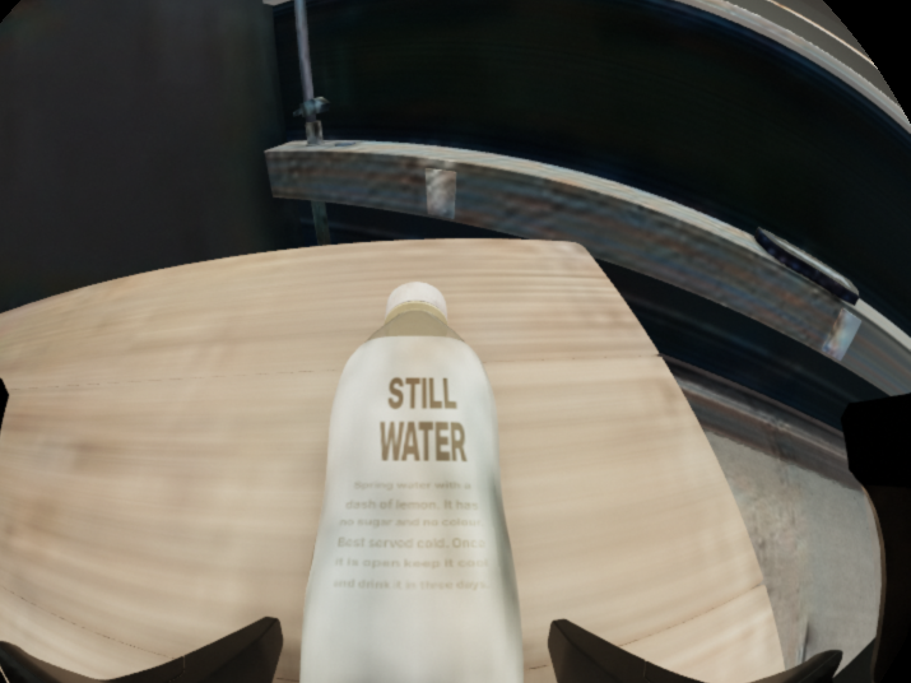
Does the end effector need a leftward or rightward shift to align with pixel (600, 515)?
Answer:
Aligning the TCP with pixel (600, 515) requires a shift to the right.
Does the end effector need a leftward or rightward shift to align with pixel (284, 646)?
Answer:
Aligning the TCP with pixel (284, 646) requires a shift to the left.
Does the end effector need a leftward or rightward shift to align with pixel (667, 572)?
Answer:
Aligning the TCP with pixel (667, 572) requires a shift to the right.
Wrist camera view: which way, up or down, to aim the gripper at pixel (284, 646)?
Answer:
In the wrist camera image, pointing straight at pixel (284, 646) requires the gripper to move down.
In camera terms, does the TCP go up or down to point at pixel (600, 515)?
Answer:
In the wrist camera frame, the gripper points at pixel (600, 515) by going up.
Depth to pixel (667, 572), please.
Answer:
From the viewpoint of this photo, pixel (667, 572) is 120 millimetres away.
